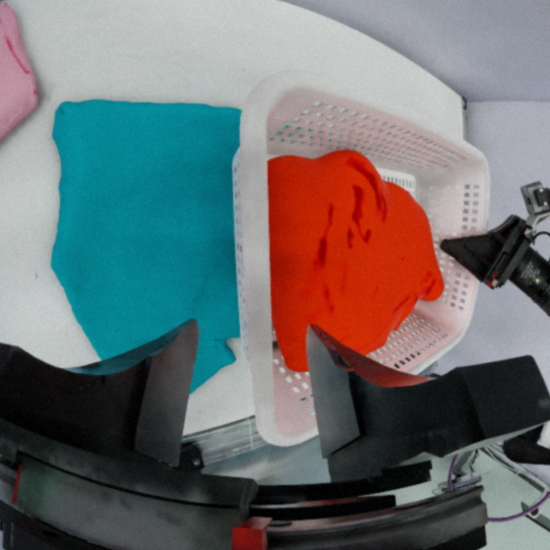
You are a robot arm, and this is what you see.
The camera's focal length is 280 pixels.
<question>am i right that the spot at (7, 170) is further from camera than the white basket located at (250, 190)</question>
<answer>yes</answer>
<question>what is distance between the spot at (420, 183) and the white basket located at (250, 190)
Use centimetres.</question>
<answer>It's about 32.9 cm.</answer>
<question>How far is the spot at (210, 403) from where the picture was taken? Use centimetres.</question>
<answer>I'd say 41.4 cm.</answer>
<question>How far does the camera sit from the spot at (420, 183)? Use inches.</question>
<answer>13.9 in from the camera.</answer>
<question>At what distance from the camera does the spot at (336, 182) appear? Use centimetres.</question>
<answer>Roughly 22.0 cm from the viewpoint.</answer>
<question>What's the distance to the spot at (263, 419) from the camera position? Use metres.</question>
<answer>0.167 m, roughly.</answer>
